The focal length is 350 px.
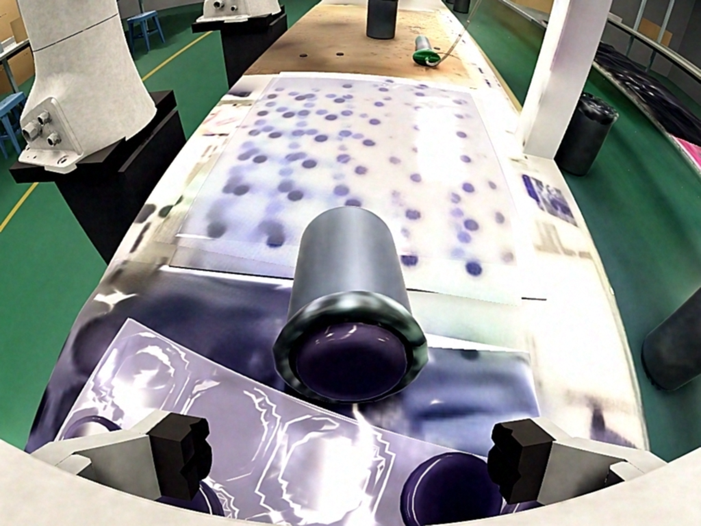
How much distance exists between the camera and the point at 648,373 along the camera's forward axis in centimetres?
21.1

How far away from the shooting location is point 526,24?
106.9 centimetres

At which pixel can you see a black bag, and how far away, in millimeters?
[624,69], 787 millimeters

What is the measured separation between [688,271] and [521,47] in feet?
2.557

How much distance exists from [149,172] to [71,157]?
104mm

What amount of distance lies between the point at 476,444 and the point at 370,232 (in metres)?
0.123

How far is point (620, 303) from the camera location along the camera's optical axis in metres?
0.259

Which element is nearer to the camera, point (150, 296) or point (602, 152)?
point (150, 296)

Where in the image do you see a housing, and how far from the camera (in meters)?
(361, 270), 0.151 meters

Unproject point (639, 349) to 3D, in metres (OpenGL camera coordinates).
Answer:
(0.252, -0.076, -0.229)

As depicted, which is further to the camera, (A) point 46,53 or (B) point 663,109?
(B) point 663,109

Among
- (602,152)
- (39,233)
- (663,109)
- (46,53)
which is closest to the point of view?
(46,53)

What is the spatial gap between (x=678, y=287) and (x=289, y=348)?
41.2 centimetres

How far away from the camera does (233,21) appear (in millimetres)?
679

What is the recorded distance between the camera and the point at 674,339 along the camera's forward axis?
186mm

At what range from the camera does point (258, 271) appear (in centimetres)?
24.2

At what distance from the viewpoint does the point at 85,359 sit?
0.172 meters

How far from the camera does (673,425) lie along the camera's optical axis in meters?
0.183

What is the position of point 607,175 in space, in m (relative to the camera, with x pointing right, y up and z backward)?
(0.358, 0.122, -0.390)

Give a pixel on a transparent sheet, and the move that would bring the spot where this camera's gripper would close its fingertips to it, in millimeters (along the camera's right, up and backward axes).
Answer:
(200, 264), offset (-111, 49, -160)

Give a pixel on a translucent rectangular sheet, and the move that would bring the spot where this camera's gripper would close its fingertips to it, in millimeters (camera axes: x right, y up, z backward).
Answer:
[437, 186], offset (77, 117, -216)
